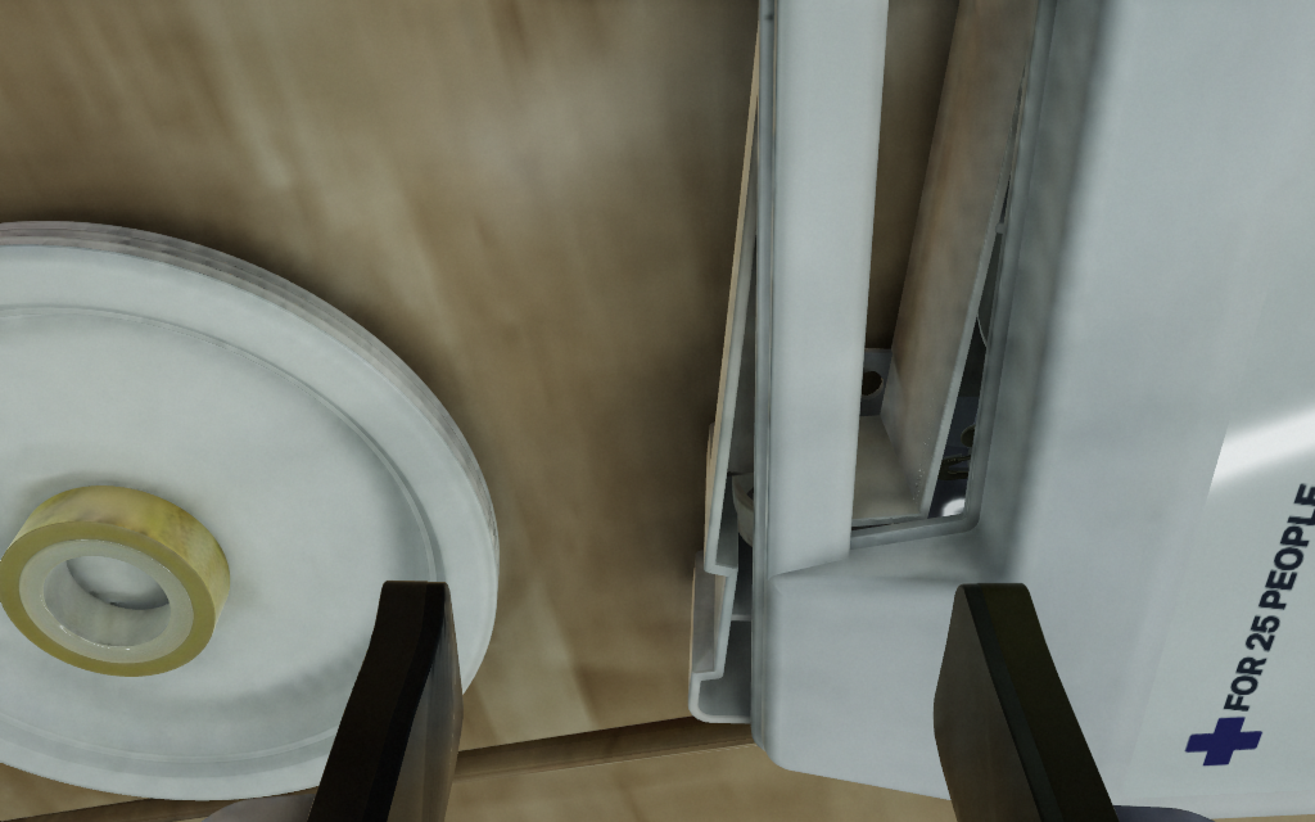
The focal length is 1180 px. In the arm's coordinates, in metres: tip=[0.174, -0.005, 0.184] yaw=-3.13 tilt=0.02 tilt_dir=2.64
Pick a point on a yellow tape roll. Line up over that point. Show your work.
Yellow tape roll: pixel (89, 516)
Spot straight below the gripper: (670, 187)
Error right in the image: about -0.121 m
Error up in the image: about -0.062 m
Image right, in the arm's axes = (cos(yaw), sin(yaw)) = (cos(-3.13), sin(-3.13)) = (-1.000, -0.012)
Image up, in the arm's axes = (-sin(yaw), cos(yaw)) = (0.012, -1.000)
Move = error right * image right + error up * image up = -0.121 * (-1.000, -0.012) + (-0.062) * (0.012, -1.000) = (0.120, 0.063) m
New position = tip + move = (0.174, -0.005) + (0.120, 0.063) = (0.294, 0.058) m
Length of the move = sqrt(0.120^2 + 0.063^2) = 0.136 m
Lined up already (within 0.02 m)? 0.136 >= 0.02, so no
